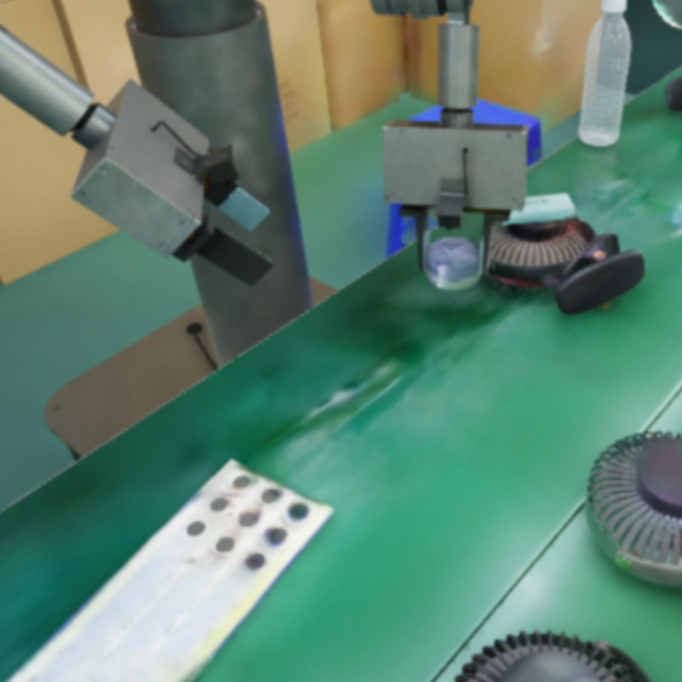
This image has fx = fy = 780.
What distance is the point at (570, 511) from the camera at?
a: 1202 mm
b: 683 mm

b

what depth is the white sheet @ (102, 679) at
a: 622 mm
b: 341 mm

a

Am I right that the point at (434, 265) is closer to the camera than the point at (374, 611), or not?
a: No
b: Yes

a

